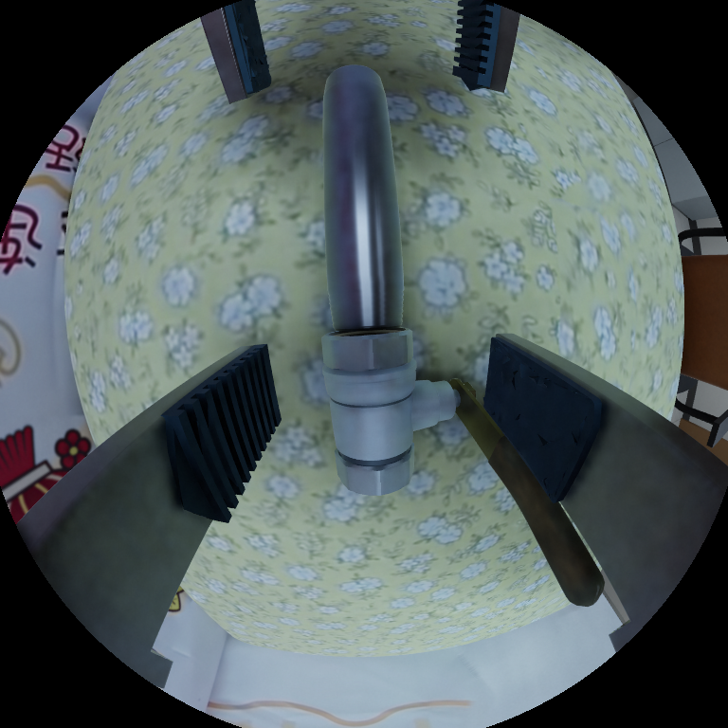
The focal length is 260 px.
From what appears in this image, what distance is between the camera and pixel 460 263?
0.397ft

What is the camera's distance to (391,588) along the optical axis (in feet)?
0.566

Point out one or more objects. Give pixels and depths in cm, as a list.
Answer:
- silver steel pipe (348, 103): 7.6 cm
- silver ball valve (367, 409): 9.7 cm

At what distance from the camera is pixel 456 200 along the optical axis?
114mm

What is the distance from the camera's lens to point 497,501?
0.151 m

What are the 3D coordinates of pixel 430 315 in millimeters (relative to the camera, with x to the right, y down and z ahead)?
(33, -24, 127)

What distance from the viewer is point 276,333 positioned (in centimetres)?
12.9

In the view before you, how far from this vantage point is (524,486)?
0.076 meters

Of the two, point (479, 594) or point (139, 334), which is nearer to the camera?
point (139, 334)

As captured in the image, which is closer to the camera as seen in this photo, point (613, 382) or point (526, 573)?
point (613, 382)

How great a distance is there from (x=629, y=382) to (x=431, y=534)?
19.5cm

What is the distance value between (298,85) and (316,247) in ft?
0.400

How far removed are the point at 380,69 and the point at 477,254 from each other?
14.3 cm

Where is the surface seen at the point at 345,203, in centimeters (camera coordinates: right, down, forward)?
(-0.7, -6.1, 8.8)

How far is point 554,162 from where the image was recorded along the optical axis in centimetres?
10.4

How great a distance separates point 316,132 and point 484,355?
0.512 ft

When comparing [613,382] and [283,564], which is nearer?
[613,382]

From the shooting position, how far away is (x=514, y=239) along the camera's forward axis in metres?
0.117
